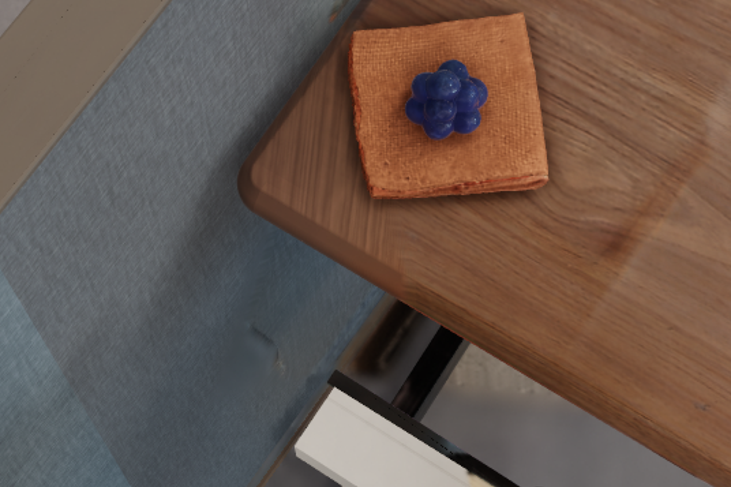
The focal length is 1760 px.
The range from the camera to the blue grapes is 39.2 inches.
The real width of the blue grapes is roughly 1.8 inches.
